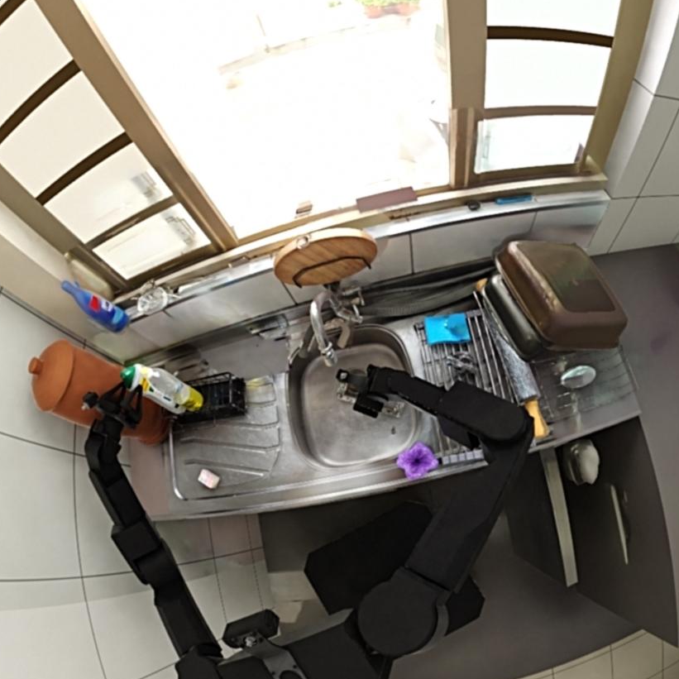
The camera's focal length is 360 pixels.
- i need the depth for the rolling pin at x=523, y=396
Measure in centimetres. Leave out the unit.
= 71.5
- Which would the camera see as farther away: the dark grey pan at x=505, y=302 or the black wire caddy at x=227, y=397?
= black wire caddy
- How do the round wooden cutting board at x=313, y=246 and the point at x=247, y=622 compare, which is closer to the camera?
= point at x=247, y=622
